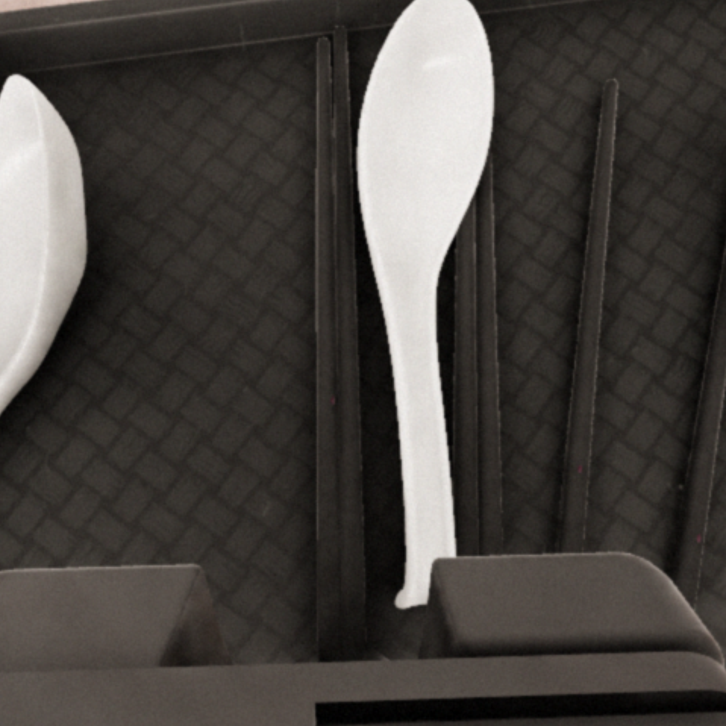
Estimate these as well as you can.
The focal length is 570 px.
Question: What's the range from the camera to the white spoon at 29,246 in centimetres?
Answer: 16.8 cm

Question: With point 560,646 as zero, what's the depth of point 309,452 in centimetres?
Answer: 12.1 cm

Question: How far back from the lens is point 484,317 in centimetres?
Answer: 16.5 cm

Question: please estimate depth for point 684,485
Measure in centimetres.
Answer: 16.1 cm

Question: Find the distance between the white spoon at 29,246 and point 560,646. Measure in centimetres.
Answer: 17.8 cm

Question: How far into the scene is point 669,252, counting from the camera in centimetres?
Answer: 17.7 cm

